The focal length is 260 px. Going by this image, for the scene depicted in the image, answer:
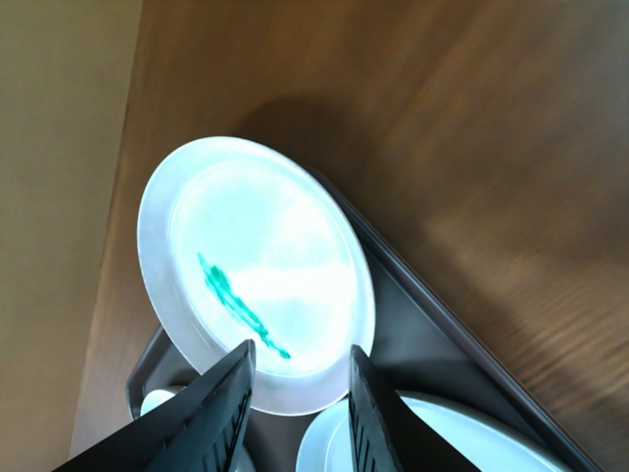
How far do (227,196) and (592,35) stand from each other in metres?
0.182

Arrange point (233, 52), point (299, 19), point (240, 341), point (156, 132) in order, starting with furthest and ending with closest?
point (156, 132), point (240, 341), point (233, 52), point (299, 19)

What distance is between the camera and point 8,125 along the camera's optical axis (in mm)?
213

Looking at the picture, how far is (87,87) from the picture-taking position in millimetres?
233

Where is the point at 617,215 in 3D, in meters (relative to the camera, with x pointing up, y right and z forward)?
(0.008, 0.113, 0.096)

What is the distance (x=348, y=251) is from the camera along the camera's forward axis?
0.145 m

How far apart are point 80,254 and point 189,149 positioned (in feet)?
0.962

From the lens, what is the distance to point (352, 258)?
144mm

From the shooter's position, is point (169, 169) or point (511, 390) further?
point (169, 169)

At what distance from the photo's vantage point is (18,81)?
20.2cm

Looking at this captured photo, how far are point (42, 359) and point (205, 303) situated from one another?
39.2 centimetres

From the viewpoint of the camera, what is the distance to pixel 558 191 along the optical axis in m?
0.104

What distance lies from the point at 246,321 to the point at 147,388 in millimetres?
248

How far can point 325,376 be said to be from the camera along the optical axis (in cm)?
17.1

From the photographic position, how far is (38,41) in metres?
0.197

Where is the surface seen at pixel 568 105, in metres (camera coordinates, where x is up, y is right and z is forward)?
(0.050, 0.097, 0.099)

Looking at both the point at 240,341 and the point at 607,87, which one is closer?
the point at 607,87
